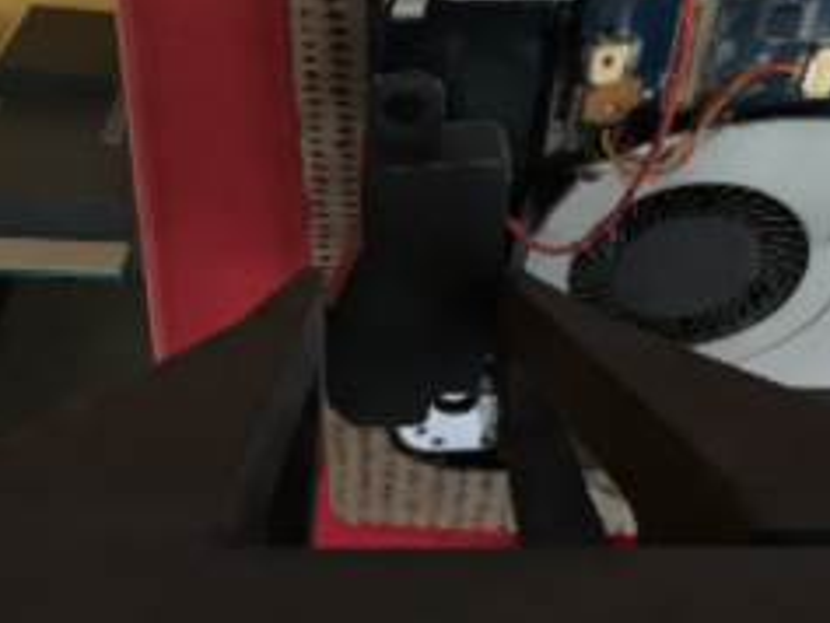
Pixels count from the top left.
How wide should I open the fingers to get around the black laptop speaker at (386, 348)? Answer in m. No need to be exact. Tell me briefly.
The true width of the black laptop speaker at (386, 348) is 0.02 metres.

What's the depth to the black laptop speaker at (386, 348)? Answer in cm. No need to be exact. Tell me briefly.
The z-distance from the camera to the black laptop speaker at (386, 348) is 14 centimetres.

